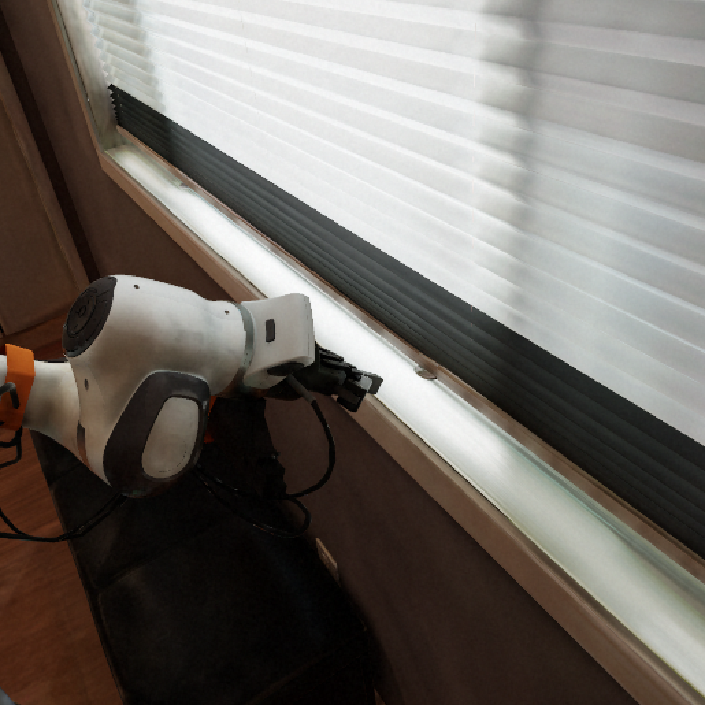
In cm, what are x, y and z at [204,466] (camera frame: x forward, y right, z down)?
(159.9, -37.0, 28.3)

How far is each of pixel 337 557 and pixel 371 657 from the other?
265 millimetres

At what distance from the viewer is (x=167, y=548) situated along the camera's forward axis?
1.411 m

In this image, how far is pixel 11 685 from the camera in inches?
64.17

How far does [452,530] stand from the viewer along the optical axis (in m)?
0.786

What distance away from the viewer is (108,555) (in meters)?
1.416

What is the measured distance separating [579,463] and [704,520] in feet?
0.381

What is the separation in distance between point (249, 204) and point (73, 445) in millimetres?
626

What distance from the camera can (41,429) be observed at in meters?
0.571

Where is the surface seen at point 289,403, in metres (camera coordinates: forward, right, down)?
(1.156, -0.114, 0.090)

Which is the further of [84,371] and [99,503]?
[99,503]

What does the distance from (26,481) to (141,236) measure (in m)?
1.054

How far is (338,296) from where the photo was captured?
0.898 m

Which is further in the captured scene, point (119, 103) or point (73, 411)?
point (119, 103)

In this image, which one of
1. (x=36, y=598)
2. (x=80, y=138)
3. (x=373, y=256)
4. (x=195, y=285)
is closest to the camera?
(x=373, y=256)

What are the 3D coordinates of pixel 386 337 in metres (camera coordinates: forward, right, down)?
(0.825, 0.043, -0.020)

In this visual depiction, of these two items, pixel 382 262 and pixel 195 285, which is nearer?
pixel 382 262

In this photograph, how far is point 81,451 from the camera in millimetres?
526

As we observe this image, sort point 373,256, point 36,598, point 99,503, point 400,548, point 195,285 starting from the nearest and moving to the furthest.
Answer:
point 373,256
point 400,548
point 195,285
point 99,503
point 36,598

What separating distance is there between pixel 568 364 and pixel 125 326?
0.382 m

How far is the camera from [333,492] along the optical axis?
45.10 inches

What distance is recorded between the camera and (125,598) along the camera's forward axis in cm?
132.7

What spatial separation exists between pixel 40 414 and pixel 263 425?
199 mm
